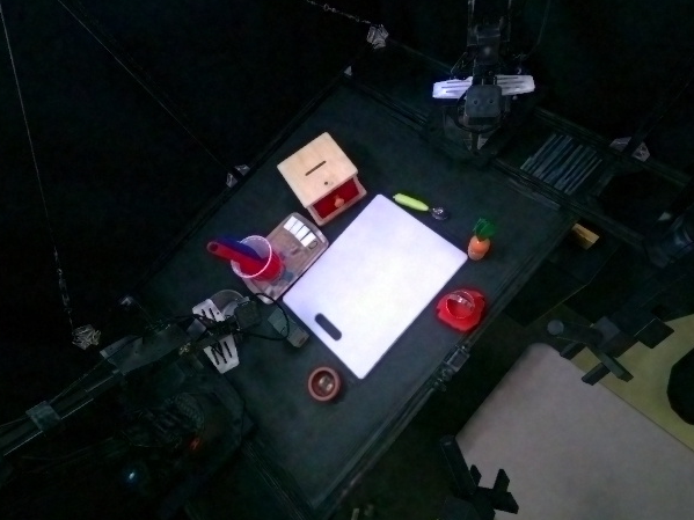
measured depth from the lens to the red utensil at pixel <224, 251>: 760 millimetres
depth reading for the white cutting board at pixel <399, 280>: 790 millimetres
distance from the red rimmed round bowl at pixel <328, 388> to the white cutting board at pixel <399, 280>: 283 millimetres
